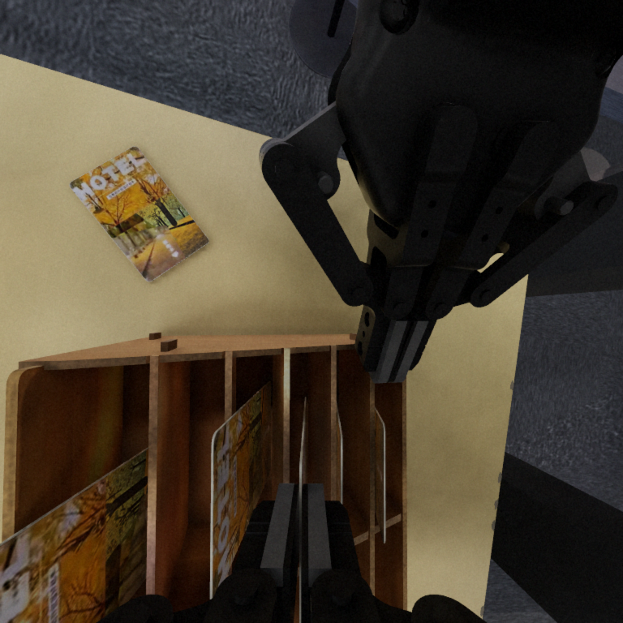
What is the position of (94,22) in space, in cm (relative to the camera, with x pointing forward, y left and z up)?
(87.9, 63.2, 84.2)

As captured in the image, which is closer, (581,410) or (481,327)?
(481,327)

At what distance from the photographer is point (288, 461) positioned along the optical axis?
12.9 centimetres

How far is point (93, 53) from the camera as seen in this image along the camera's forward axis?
0.877 metres

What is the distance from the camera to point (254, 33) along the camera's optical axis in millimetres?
980

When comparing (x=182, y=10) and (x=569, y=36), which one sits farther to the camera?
(x=182, y=10)

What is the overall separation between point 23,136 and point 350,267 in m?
0.256

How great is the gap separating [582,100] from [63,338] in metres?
0.288

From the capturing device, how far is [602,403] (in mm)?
1258

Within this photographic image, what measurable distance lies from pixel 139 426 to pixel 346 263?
0.129 meters

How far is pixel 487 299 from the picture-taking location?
0.119m

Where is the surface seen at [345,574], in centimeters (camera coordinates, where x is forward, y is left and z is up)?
(6.3, -0.7, -5.5)

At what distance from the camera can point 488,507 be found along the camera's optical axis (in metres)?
0.278

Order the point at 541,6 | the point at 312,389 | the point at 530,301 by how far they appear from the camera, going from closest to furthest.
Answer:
1. the point at 541,6
2. the point at 312,389
3. the point at 530,301

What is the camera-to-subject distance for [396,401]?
0.179 metres

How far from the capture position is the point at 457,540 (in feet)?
0.887

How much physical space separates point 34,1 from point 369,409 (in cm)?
140.7
